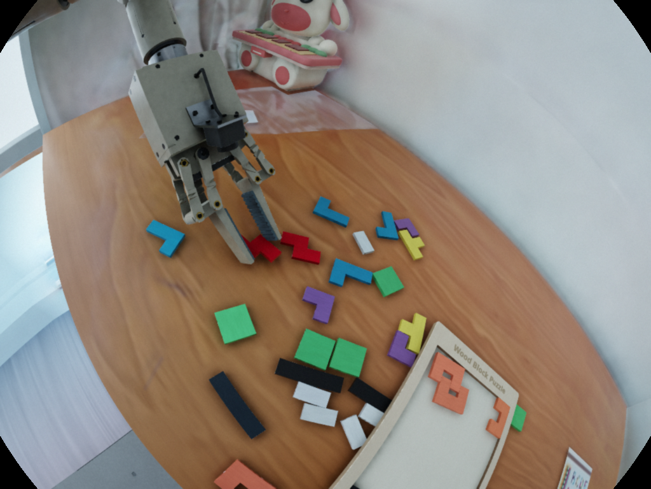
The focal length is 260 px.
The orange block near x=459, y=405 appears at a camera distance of twenty-one centimetres.
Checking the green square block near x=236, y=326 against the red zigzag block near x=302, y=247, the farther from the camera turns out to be the red zigzag block.
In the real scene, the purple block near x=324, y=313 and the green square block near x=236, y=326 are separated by eight centimetres, point to point.
